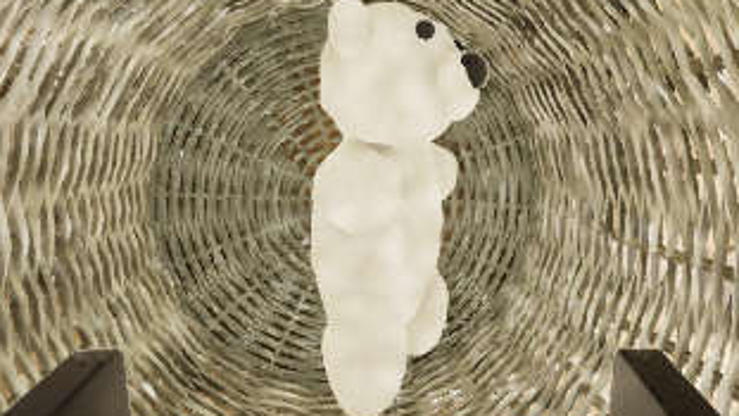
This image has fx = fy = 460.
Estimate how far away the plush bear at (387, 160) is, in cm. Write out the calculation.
Actual size ≈ 12.5 cm
Edges: (344, 408), (414, 12)
Size in pixels = √((414 − 344)² + (408 − 12)²) = 402 px
Distance from the camera = focal length × actual size / size in pixels = 460 × 12.5 / 402 = 14.3 cm
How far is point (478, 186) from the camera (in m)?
0.216
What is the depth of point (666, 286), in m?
0.142
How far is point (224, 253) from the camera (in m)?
0.213
